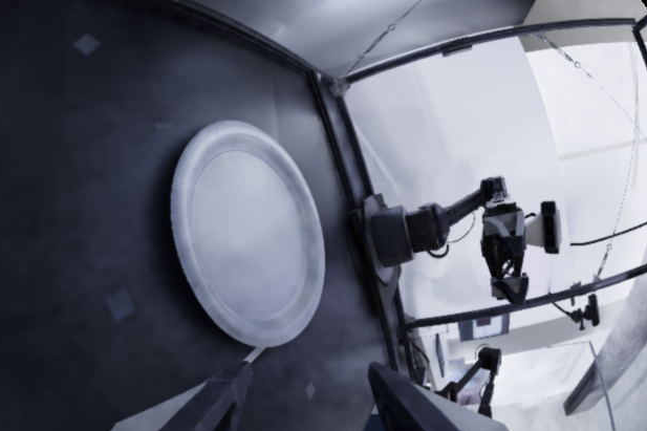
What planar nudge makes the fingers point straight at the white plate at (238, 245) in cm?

7.6 cm left / 1.0 cm up.

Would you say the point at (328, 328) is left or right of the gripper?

Right.

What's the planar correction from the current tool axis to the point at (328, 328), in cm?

2.7 cm right / 15.7 cm down.

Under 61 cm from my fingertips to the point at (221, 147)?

Yep.

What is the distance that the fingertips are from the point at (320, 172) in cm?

About 42.3 cm.

